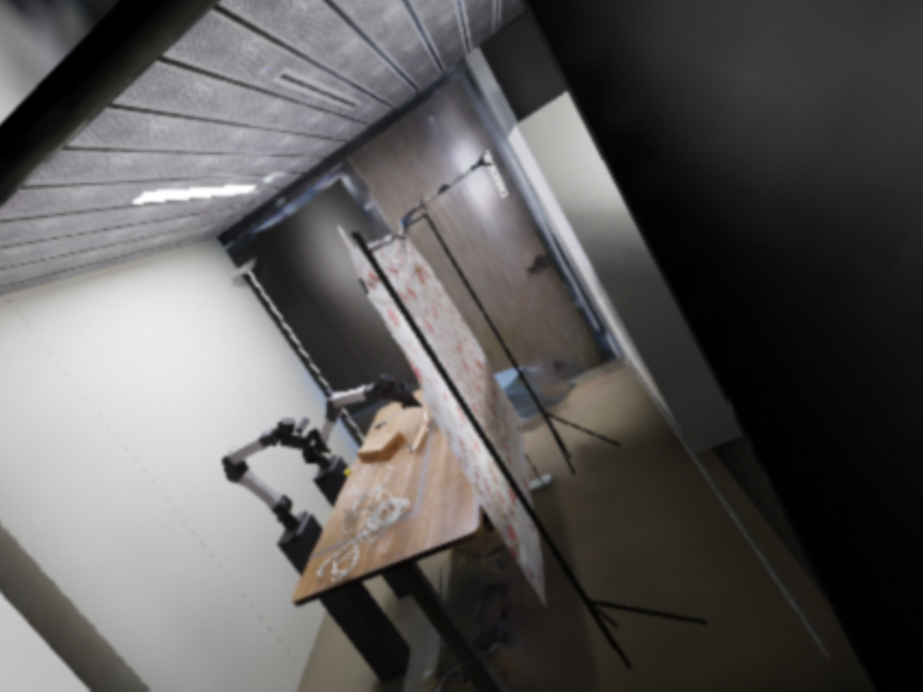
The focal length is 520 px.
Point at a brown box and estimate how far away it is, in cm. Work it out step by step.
Pixel: (382, 445)
Edges: (365, 463), (398, 431)
Apparent size = √((398 - 365)² + (463 - 431)²) = 46 px
True size ≈ 22.3 cm
Distance = focal length · true size / apparent size = 520 · 22.3 / 46 = 252.1 cm
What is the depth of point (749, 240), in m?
1.101
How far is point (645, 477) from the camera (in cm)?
264.2
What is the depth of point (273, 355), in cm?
410.4
